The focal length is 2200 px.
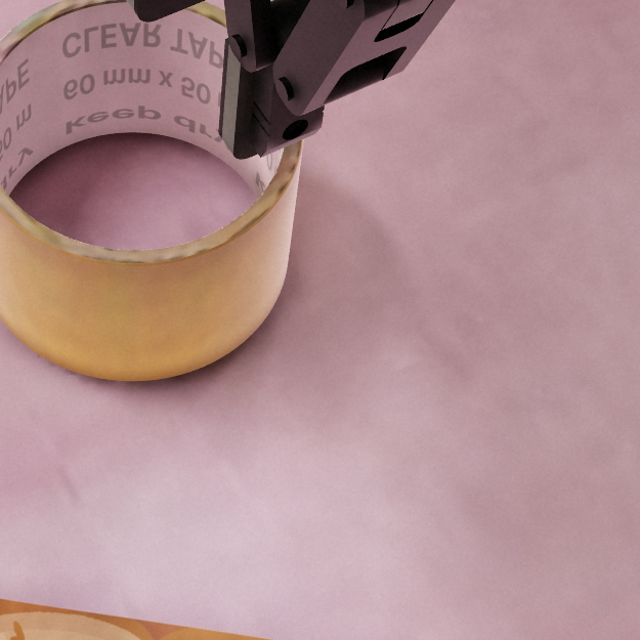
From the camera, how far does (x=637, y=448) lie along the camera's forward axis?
58.4cm

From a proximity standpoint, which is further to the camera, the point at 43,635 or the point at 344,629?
the point at 344,629

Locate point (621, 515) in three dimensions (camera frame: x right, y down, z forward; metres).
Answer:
(0.078, 0.051, 0.573)

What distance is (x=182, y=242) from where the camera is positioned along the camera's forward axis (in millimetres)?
605

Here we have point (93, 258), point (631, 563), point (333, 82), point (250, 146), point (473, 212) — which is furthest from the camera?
point (473, 212)

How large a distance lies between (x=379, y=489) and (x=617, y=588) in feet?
0.217

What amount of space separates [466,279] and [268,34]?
0.175 metres

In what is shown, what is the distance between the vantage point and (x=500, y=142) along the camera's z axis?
630 mm

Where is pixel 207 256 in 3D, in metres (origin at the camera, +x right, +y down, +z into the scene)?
(-0.027, -0.015, 0.535)

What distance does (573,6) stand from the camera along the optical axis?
0.657 metres

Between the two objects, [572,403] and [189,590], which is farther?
[572,403]

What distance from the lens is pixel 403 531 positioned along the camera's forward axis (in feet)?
1.857

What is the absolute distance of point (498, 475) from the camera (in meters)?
0.576

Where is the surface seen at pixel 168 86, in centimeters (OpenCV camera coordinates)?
(-4.1, -6.4, 60.1)

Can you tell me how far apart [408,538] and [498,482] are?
0.029 metres

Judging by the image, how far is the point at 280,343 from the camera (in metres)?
0.591

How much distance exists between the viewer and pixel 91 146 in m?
0.618

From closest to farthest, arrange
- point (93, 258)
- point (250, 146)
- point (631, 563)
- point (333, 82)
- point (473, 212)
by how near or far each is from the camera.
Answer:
point (333, 82)
point (250, 146)
point (93, 258)
point (631, 563)
point (473, 212)

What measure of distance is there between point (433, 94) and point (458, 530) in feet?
0.454

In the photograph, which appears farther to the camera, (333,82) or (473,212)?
(473,212)

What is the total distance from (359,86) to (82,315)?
139mm

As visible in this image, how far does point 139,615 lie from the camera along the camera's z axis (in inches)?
21.61
